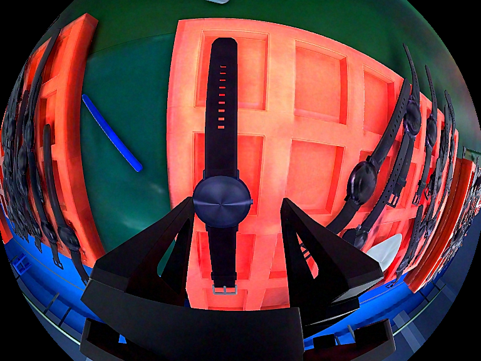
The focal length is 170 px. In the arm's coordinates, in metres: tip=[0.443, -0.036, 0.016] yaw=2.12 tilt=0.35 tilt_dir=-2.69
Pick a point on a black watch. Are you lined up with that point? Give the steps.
Black watch: pixel (215, 197)
Where the gripper would land: (237, 199)
Offset right in the picture: about -0.015 m
Offset up in the picture: about 0.002 m
Picture right, in the arm's axes = (cos(yaw), sin(yaw)) = (cos(2.12), sin(2.12)) = (-0.522, 0.853)
Picture up, in the arm's axes = (-sin(yaw), cos(yaw)) = (-0.853, -0.522)
Move = offset right * picture right + offset up * picture up = -0.015 * (-0.522, 0.853) + 0.002 * (-0.853, -0.522) = (0.006, -0.014) m
Goal = tip + move = (0.443, -0.036) + (0.006, -0.014) = (0.449, -0.050) m
Distance to move = sqrt(0.006^2 + (-0.014)^2) = 0.015 m
Lined up (within 0.02 m)? 0.015 < 0.02, so yes
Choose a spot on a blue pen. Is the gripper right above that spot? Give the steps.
Blue pen: pixel (86, 99)
Where the gripper would land: (237, 199)
Offset right in the picture: about -0.167 m
Offset up in the picture: about 0.096 m
Picture right, in the arm's axes = (cos(yaw), sin(yaw)) = (cos(2.12), sin(2.12)) = (-0.522, 0.853)
Picture up, in the arm's axes = (-sin(yaw), cos(yaw)) = (-0.853, -0.522)
Move = offset right * picture right + offset up * picture up = -0.167 * (-0.522, 0.853) + 0.096 * (-0.853, -0.522) = (0.005, -0.193) m
Goal = tip + move = (0.443, -0.036) + (0.005, -0.193) = (0.448, -0.229) m
Distance to move = sqrt(0.005^2 + (-0.193)^2) = 0.193 m
Lined up (within 0.02 m)? 0.193 >= 0.02, so no
